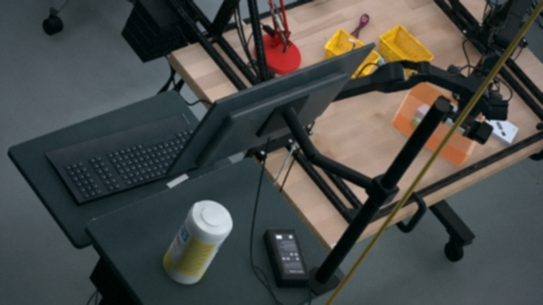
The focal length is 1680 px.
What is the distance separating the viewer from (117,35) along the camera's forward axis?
19.529 ft

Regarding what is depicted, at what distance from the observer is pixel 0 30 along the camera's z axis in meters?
5.754

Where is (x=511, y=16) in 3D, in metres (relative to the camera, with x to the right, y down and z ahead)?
(0.706, -0.401, 4.936)

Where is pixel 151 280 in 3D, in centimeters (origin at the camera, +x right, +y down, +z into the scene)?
(-29.5, 31.5, 411.4)

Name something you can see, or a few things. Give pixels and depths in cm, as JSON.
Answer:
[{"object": "wipes canister", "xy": [198, 245], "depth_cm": 402.6}, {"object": "keyboard", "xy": [90, 170], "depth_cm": 434.5}, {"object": "yellow bin", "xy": [397, 52], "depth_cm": 520.9}, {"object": "power brick", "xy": [286, 247], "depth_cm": 429.0}]

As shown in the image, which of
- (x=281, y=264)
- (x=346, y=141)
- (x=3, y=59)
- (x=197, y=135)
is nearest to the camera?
(x=197, y=135)

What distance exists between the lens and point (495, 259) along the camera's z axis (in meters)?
5.960

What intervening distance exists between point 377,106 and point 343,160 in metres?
0.277

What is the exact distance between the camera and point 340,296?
18.309 feet

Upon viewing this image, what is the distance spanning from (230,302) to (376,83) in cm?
83.8

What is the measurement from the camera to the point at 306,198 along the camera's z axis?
4.681 m

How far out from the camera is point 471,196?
611.7cm

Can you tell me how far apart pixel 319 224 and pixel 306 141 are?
2.122 ft

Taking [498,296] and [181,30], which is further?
[498,296]

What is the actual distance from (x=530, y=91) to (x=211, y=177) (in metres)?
1.378

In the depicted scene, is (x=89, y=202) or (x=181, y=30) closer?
(x=89, y=202)

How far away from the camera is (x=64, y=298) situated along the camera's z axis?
515.8 centimetres

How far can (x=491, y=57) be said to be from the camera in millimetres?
4857
